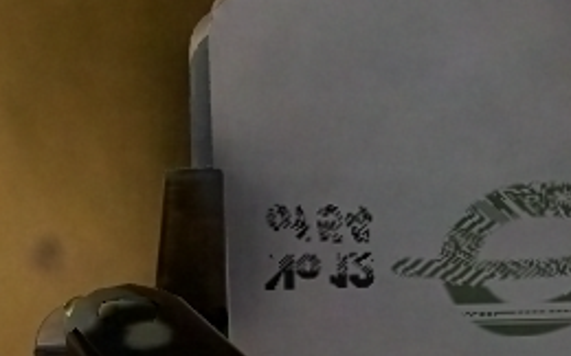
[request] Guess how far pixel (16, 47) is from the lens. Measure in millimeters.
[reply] about 171 mm
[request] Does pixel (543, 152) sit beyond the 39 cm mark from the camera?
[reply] no
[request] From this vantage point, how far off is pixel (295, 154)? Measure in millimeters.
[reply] about 157 mm
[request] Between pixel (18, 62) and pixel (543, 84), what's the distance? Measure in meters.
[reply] about 0.067 m
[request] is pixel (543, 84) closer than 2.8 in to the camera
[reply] no
